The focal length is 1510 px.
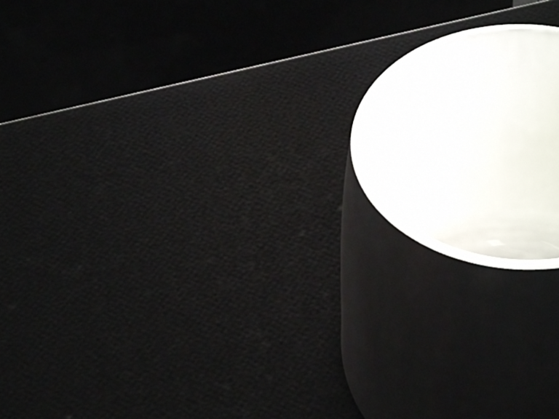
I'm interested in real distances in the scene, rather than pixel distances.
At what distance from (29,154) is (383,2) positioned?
51.5 cm

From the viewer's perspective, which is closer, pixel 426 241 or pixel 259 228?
pixel 426 241

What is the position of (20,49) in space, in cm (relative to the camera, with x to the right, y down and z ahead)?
(-16.2, -10.0, 94.2)

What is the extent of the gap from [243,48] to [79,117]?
0.48 m

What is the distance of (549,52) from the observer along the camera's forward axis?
38.9 cm

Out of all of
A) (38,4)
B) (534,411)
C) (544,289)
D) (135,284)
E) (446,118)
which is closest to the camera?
(544,289)

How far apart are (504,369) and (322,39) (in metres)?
0.65

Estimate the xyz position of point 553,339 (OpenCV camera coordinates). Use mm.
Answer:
(63, 30, 345)

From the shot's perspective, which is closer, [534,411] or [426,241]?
[426,241]

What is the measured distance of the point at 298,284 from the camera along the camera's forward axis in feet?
1.48

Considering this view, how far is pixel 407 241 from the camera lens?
342 millimetres

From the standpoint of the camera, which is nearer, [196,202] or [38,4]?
[196,202]

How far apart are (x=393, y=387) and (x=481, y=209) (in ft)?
0.27

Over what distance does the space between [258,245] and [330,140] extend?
50 millimetres

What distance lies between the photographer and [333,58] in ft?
1.70

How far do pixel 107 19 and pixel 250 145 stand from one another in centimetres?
46.8

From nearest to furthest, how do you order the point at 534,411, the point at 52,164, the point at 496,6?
the point at 534,411 → the point at 52,164 → the point at 496,6

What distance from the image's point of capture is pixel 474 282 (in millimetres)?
337

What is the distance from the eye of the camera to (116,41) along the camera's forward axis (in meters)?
0.95

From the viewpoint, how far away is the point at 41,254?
1.531ft

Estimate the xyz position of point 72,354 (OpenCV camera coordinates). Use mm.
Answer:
(-60, 42, 439)

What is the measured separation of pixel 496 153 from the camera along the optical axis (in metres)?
0.42

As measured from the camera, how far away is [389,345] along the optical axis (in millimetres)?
370
